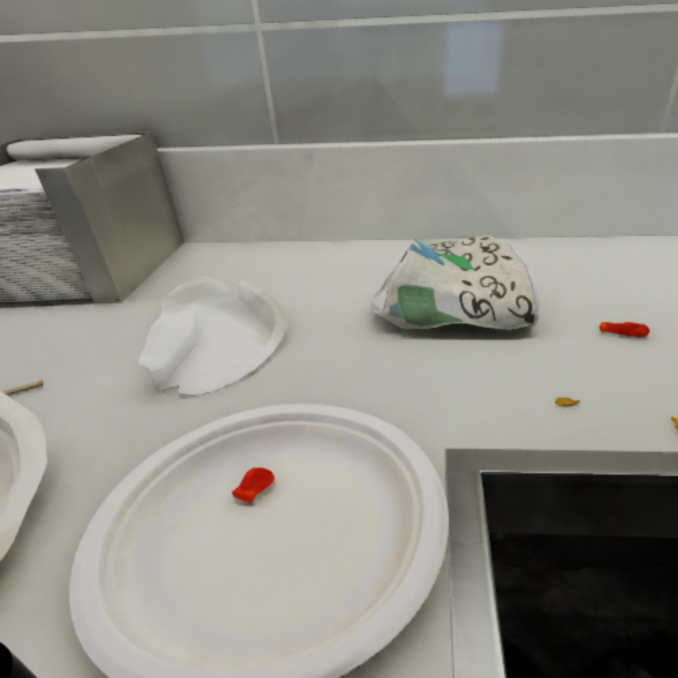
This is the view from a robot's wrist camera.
Operator: Find the distance between the napkin dispenser near <112, 192> and the camera. Use metres. Leave out the unit.
Robot: 0.449
Operator: Find the distance between the white crumpled plate near <217, 326> and the camera. Use metres. Leave out the unit.
Robot: 0.386
Operator: Find the distance between the surface at <193, 116> and the camera. Use metres. Leave out the unit.
Robot: 0.539
